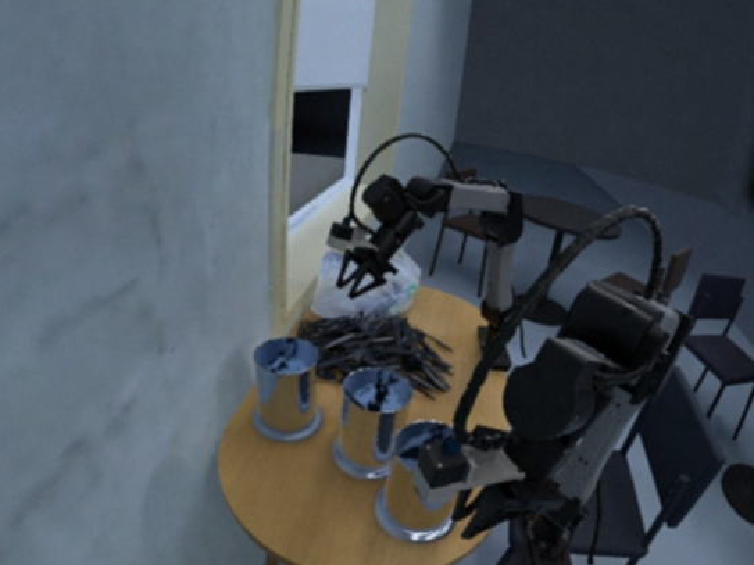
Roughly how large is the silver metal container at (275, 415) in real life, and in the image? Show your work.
Real size ≈ 21.7 cm
Edges: (288, 337), (288, 442)
Size in pixels = 442 - 337 = 105 px
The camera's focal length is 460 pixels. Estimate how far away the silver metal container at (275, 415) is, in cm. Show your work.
Depth = focal length · real size / size in pixels = 460 · 21.7 / 105 = 95.1 cm
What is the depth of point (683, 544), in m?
1.449
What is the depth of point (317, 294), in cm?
128.8
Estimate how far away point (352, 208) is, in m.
0.788
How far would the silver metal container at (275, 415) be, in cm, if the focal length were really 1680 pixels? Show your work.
Depth = focal length · real size / size in pixels = 1680 · 21.7 / 105 = 347.2 cm
